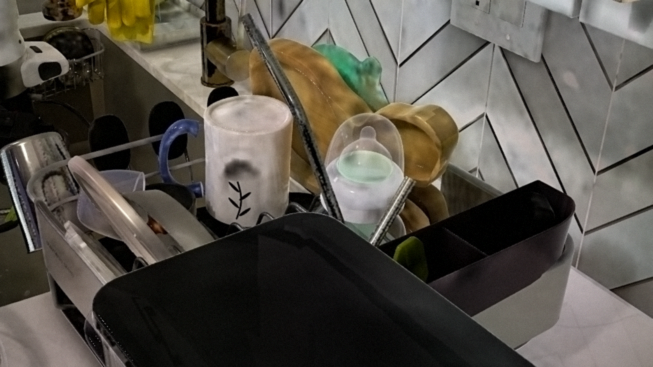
(1) Note to self: check how much farther the sink caddy @ (97, 52) is from the camera than point (458, 69). Use meters. Round it.
Solution: 0.50
(2) Looking at this photo, what's the depth of point (310, 236)? Use meters. Round it.
Solution: 0.41
(3) Give the depth of point (181, 281) relative to the camera. Use meters. Round it.
Solution: 0.37
(4) Can you tell if point (85, 18) is more than 0.9 m away from the camera?
Solution: Yes.
(5) Distance of point (261, 171) from the lens? Use meters. Round it.
Solution: 0.76
(6) How far off is point (327, 81) from whoever took this picture? Use meters. Round it.
Solution: 0.72
(7) From where this photo was taken, how far away is point (178, 324)? Use meters. Round it.
Solution: 0.35
